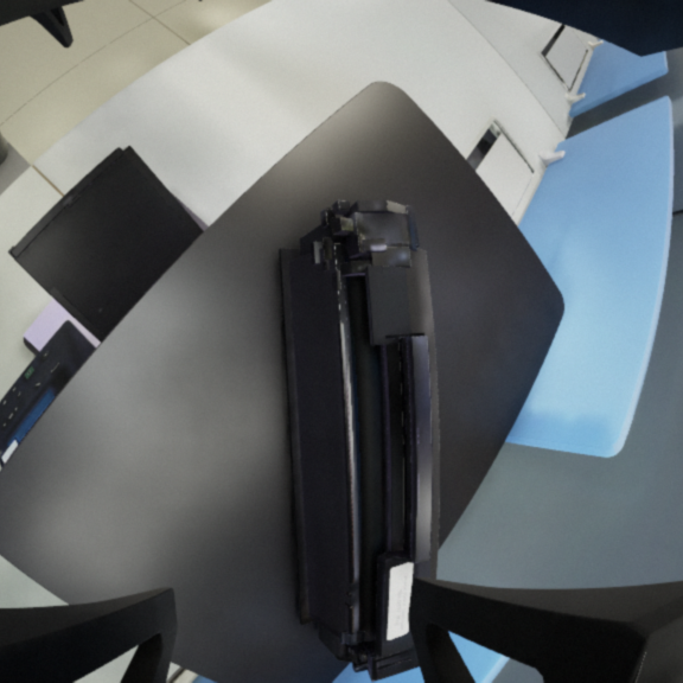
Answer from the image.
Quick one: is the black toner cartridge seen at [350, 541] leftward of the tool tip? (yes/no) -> No.
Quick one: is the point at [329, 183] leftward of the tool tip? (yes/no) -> No.
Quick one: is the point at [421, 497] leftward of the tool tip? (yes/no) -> No.
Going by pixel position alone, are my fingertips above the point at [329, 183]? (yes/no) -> No.
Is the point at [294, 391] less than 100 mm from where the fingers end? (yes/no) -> No.
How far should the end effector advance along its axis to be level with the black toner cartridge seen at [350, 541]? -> Roughly 3.9 in.
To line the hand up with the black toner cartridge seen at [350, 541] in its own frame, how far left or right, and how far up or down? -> Right by 1.2 in / down by 0.9 in.
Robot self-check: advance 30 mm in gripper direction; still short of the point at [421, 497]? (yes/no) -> Yes.
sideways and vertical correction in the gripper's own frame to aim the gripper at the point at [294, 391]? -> Right by 0.1 in / up by 2.0 in.
